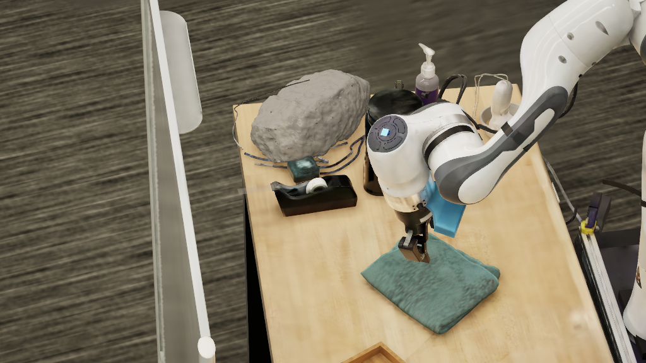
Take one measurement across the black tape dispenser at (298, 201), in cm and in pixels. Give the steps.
Real size ≈ 5.9 cm
Endpoints: (296, 184), (300, 214)
Apparent size = √((300 − 296)² + (214 − 184)²) = 30 px
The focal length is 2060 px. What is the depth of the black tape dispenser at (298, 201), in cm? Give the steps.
Distance = focal length × real size ÷ apparent size = 2060 × 5.9 ÷ 30 = 405.1 cm
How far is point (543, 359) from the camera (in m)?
3.626
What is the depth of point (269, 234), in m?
3.891
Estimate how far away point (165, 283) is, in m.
4.159
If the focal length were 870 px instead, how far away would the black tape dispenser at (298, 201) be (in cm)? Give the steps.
Distance = focal length × real size ÷ apparent size = 870 × 5.9 ÷ 30 = 171.1 cm
